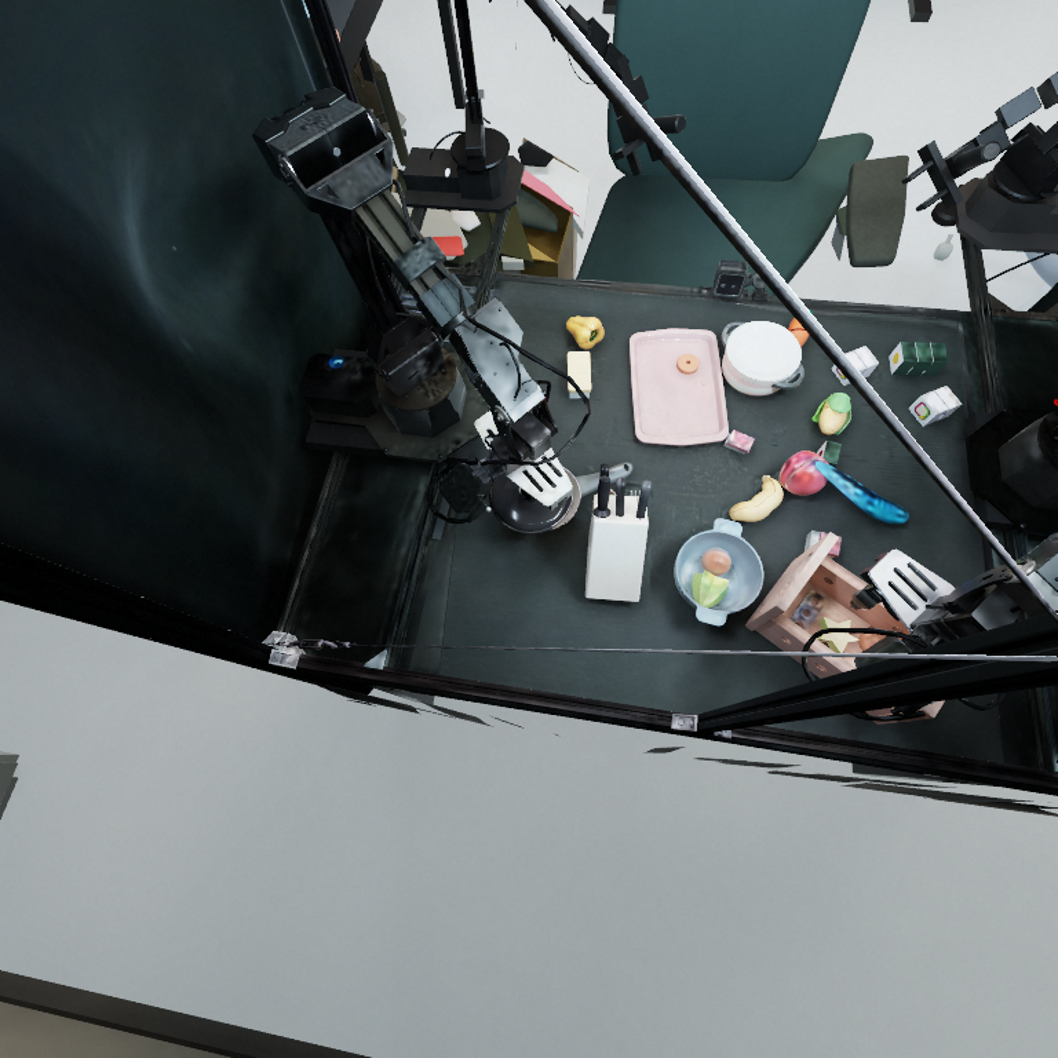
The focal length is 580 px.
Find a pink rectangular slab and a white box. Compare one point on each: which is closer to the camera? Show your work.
Pink rectangular slab: pixel (670, 401), depth ≈ 96.0 cm
White box: pixel (606, 540), depth ≈ 76.4 cm
Comparison: 76.4 < 96.0
Closer to the camera: white box
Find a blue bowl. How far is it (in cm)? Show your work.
Location: (748, 566)
Opposite edges: (693, 535), (745, 608)
Size in pixels = √((745 − 693)² + (608 − 535)²) = 90 px
Physical size ≈ 12.2 cm
Distance from the camera = focal length × physical size ÷ size in pixels = 580 × 12.2 ÷ 90 = 78.6 cm
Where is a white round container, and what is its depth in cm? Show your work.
Location: (766, 346)
Opposite edges: (726, 351), (800, 351)
Size in pixels = 800 − 726 = 74 px
Physical size ≈ 11.6 cm
Distance from the camera = focal length × physical size ÷ size in pixels = 580 × 11.6 ÷ 74 = 90.9 cm
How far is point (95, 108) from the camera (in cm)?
48.1
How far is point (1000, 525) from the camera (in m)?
0.827
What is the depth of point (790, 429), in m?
0.932
